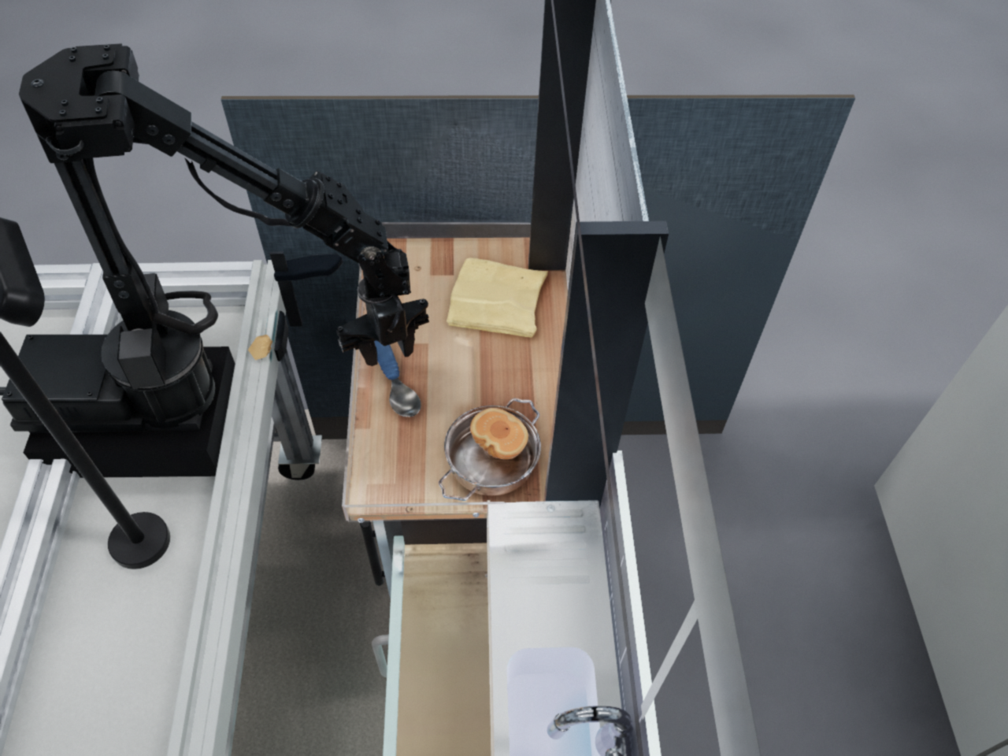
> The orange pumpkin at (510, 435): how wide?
6 centimeters
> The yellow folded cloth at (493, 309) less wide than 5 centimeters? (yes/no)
no
